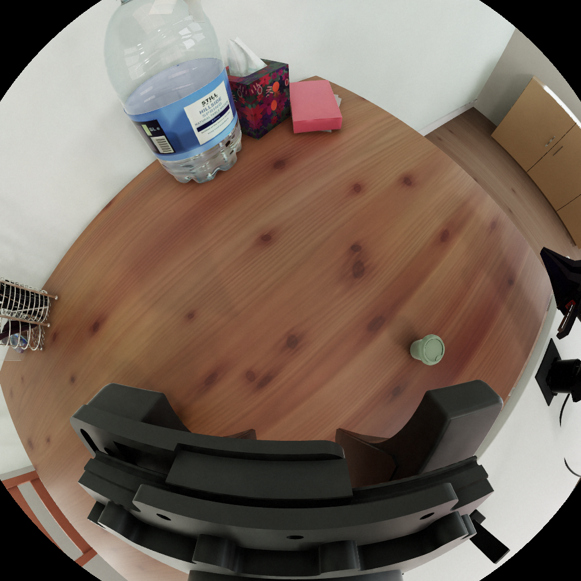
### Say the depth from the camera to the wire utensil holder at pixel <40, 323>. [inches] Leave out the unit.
10.6

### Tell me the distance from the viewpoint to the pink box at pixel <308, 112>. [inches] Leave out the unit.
13.0

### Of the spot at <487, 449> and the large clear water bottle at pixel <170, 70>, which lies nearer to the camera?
large clear water bottle at pixel <170, 70>

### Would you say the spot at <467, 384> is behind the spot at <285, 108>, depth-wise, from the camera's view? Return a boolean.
False

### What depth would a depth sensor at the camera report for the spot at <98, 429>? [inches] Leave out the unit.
1.2

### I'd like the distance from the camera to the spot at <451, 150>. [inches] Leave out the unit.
49.2

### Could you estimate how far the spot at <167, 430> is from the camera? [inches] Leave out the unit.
1.4

